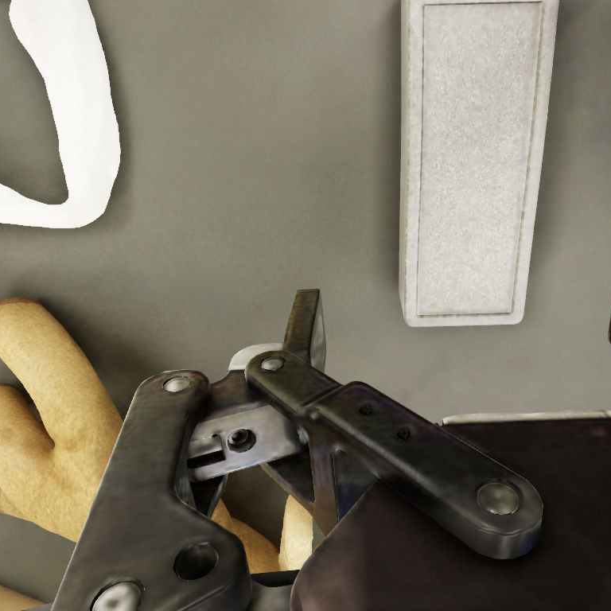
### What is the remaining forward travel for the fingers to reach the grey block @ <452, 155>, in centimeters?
It's 4.8 cm.

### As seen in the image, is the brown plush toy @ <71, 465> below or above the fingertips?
In the image, the brown plush toy @ <71, 465> is below the fingertips.

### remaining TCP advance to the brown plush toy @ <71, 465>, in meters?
Around 0.010 m forward.

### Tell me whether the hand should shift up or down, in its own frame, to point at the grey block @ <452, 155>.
It's up.

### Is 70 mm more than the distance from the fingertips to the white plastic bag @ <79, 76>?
no

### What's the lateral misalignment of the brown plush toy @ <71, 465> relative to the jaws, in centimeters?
Just about 14.5 cm left.

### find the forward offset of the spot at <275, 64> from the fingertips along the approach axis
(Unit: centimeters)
Roughly 7.6 cm ahead of the tips.

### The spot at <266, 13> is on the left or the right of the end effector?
From what I can see, left.

